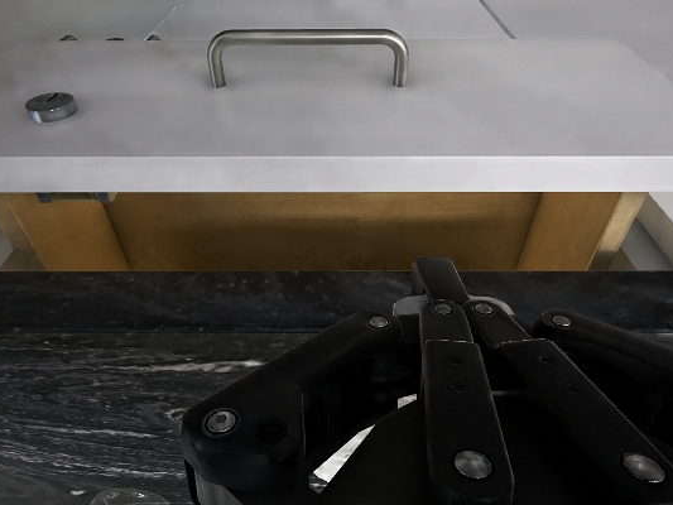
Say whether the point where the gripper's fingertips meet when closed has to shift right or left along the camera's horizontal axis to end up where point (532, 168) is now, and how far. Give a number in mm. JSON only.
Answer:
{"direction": "right", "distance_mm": 52}

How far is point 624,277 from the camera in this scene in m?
0.227

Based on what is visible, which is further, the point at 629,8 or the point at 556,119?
the point at 629,8

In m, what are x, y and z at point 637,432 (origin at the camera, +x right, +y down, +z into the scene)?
(0.050, 0.030, 0.077)

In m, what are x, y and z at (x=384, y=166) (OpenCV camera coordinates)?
(0.021, -0.038, 0.206)

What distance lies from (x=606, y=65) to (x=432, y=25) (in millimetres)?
320

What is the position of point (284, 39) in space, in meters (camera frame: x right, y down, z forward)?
(-0.027, -0.110, 0.242)

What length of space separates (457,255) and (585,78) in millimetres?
157

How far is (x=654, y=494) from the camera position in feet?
0.216

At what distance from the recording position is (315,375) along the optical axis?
0.098 m

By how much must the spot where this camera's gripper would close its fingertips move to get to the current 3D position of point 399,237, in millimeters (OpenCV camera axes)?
(15, -22, 195)

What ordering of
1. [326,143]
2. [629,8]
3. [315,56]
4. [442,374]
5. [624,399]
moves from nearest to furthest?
1. [442,374]
2. [624,399]
3. [326,143]
4. [315,56]
5. [629,8]

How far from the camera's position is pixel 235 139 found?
0.705 ft

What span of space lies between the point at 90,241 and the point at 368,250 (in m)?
0.205

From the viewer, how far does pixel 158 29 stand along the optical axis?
21.85 inches

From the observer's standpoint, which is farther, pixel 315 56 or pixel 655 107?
pixel 315 56

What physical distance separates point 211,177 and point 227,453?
15.3 centimetres

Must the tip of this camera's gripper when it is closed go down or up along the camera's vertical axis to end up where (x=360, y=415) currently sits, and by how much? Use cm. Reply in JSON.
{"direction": "down", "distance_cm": 3.1}

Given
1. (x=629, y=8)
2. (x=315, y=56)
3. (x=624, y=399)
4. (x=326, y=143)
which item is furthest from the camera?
(x=629, y=8)

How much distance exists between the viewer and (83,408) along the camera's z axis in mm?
249

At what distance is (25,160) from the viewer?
0.205 m

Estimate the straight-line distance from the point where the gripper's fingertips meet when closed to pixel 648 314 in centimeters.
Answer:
11.3

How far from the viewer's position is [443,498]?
0.224ft

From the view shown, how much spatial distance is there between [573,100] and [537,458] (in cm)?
22.0

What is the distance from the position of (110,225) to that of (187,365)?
7.38 inches

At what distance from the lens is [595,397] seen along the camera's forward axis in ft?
0.278

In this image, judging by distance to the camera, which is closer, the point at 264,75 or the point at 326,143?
the point at 326,143
